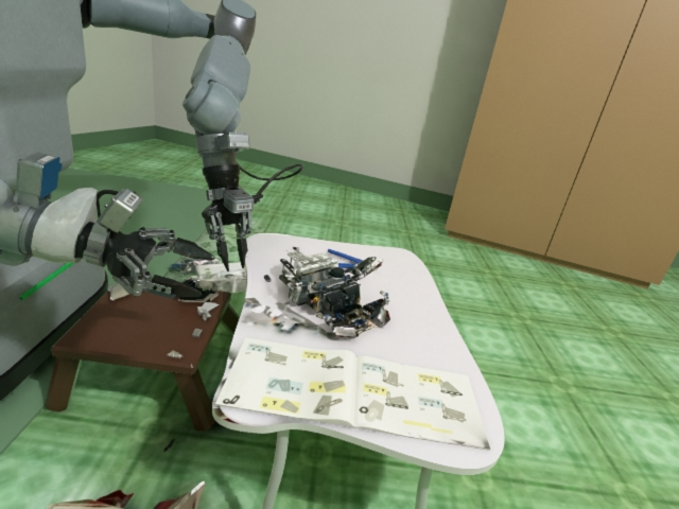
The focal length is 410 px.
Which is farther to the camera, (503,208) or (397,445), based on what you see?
(503,208)

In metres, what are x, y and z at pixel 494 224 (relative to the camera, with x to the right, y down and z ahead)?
(0.697, -0.136, 1.852)

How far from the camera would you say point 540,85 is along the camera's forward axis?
1.605 m

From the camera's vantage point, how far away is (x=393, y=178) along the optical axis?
94.67 inches

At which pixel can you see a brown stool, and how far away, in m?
(124, 318), 0.819 m

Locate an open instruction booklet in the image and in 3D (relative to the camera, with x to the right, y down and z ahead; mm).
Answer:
(428, 417), at (120, 221, 561)

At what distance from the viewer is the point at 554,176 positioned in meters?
1.700

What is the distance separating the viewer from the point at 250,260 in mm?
901

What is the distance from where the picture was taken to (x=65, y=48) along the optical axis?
2.323 feet

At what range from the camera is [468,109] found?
2135 mm

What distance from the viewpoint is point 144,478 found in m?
0.702

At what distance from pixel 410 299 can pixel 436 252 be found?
0.972m

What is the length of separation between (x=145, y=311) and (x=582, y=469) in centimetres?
95.9

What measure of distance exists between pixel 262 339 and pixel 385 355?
200 mm

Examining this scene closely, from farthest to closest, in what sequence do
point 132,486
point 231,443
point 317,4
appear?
1. point 317,4
2. point 231,443
3. point 132,486

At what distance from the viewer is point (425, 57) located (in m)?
2.119

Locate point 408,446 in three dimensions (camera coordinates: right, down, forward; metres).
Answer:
(0.087, 0.240, 0.515)

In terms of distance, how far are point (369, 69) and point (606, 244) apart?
4.740 ft

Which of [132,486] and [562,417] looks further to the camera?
[562,417]
